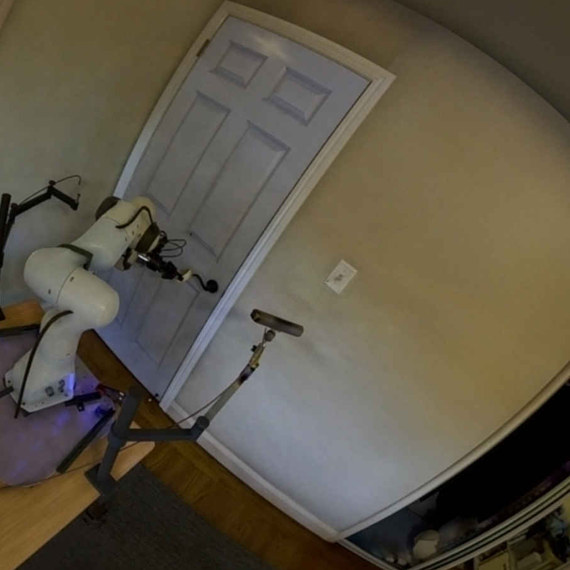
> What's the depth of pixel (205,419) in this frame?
2.1 ft
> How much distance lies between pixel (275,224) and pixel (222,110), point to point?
2.0 ft
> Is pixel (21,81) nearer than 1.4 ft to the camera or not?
No
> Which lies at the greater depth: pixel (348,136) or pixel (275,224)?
Pixel (275,224)
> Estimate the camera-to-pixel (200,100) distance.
4.5 ft
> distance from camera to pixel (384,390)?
4.3 ft
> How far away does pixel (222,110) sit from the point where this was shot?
4.4 ft
